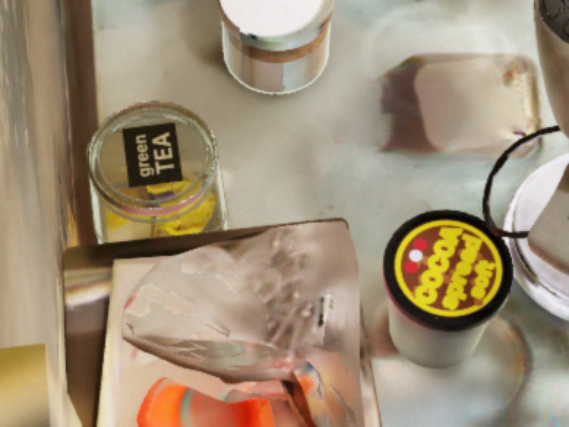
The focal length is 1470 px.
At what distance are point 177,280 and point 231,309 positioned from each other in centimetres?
4.6

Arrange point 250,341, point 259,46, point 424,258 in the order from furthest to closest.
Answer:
point 259,46 > point 424,258 > point 250,341

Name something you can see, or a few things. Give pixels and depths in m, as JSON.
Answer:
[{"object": "small white-lidded jar", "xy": [239, 56], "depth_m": 1.244}]

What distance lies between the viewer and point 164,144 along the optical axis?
1.108m

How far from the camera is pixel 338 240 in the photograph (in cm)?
102.2

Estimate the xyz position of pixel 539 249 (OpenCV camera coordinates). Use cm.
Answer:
(16.4, 2.3, 93.9)

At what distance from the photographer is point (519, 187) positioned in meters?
1.207

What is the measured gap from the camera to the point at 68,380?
101.4cm

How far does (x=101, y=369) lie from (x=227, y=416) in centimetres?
10.2

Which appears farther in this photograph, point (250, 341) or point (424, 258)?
point (424, 258)

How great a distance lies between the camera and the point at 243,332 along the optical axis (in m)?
0.995

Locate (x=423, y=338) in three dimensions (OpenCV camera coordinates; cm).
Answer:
(10.4, 9.4, 109.8)

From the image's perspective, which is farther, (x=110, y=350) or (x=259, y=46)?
(x=259, y=46)

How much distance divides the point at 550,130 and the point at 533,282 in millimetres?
188

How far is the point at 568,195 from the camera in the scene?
3.089 feet

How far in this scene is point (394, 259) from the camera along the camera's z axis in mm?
1082

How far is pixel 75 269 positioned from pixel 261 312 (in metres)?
0.147

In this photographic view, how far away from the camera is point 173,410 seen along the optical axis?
977 mm
